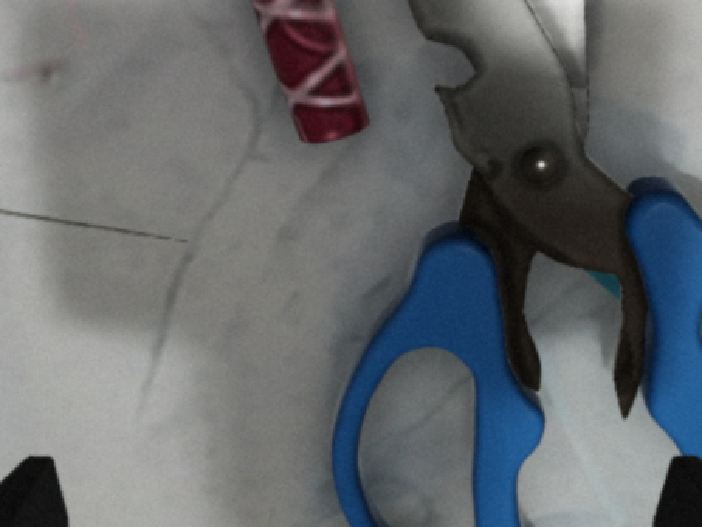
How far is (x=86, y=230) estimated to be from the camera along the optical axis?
22.1 cm

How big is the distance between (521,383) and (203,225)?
0.256ft

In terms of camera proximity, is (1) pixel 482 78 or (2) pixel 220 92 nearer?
(1) pixel 482 78

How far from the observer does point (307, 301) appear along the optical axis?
0.23 m

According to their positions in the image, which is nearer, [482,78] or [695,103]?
[482,78]

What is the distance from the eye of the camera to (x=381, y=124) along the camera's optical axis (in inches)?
8.35

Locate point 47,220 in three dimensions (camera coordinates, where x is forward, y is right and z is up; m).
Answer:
(0.218, -0.067, 0.009)

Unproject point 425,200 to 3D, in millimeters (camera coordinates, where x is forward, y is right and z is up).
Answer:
(219, 16, 14)

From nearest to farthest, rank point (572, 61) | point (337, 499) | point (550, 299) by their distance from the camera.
1. point (572, 61)
2. point (550, 299)
3. point (337, 499)

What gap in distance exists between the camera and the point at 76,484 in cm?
24.6

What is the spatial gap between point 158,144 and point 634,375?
0.370 feet

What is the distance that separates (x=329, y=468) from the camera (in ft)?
0.80

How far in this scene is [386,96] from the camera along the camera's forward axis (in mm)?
210

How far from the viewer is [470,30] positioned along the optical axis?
0.19 metres

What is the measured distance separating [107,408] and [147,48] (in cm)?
8.7

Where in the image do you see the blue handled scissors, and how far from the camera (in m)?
[540,163], 0.193 m

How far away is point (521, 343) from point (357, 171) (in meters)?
0.05

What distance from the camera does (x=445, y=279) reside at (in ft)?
0.67
